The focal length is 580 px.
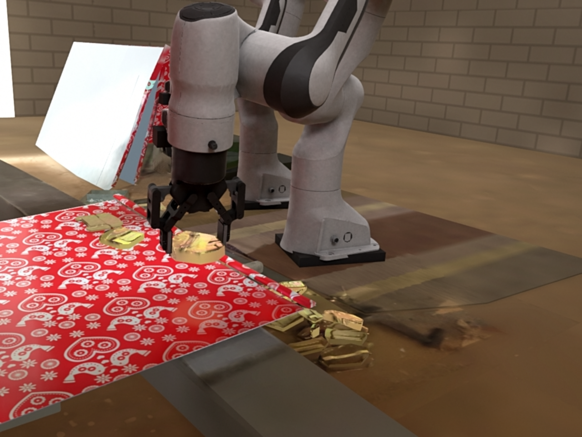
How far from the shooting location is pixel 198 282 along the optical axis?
88.5 centimetres

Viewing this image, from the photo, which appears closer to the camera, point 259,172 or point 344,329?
point 344,329

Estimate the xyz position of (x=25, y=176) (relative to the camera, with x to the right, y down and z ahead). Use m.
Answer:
(-0.646, -0.101, 1.412)

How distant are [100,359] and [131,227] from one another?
0.444 meters

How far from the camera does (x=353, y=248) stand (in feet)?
4.211

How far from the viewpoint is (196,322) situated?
0.769m

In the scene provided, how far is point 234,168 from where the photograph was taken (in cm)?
208.1

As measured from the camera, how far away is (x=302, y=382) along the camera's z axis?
0.673 m

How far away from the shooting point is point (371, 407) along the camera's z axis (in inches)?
25.11

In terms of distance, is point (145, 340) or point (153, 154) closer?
point (145, 340)

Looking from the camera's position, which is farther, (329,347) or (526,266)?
(526,266)

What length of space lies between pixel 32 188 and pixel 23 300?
578 millimetres

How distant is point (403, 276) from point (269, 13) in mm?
641

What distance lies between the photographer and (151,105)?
1.877 m

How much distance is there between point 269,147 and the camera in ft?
5.404

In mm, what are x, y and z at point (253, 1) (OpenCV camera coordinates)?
(-89, -513, 1372)

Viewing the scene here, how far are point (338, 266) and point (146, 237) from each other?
41.9 centimetres

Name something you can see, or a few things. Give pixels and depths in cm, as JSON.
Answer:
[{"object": "yellowish flat chunk", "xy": [181, 251], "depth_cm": 83.0}]
